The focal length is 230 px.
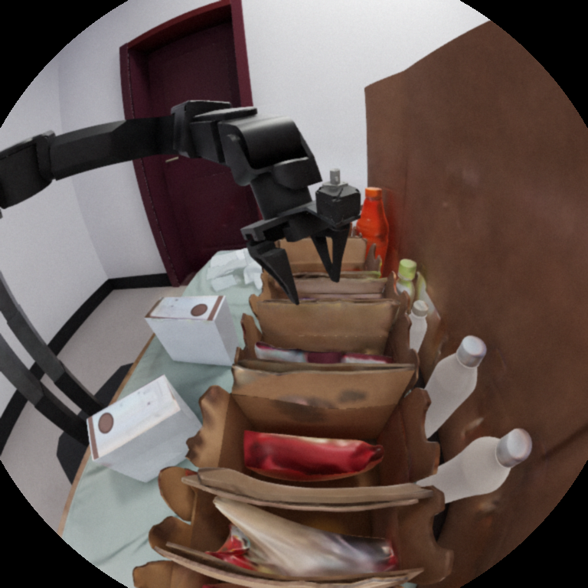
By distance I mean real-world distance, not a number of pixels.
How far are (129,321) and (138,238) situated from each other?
0.68 metres

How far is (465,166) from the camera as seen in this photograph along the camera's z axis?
22.7 cm

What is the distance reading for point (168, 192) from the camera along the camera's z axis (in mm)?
1560

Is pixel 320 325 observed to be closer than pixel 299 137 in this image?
No

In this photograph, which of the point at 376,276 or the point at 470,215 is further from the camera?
the point at 376,276

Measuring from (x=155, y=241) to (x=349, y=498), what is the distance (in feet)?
6.27

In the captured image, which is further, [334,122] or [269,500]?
[334,122]

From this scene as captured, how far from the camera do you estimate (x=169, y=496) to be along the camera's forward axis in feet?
0.46

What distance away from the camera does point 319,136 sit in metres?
1.11

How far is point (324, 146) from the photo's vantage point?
3.750 ft

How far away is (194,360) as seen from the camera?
19.45 inches

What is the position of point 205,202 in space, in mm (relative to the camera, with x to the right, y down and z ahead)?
(-682, -706, 1611)

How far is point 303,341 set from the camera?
37.7 cm

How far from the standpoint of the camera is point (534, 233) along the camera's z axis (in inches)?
5.19

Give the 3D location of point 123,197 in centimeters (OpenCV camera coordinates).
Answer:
(-133.5, -75.3, 137.1)

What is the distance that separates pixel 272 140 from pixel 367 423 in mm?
363

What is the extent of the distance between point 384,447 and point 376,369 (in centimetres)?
15.2
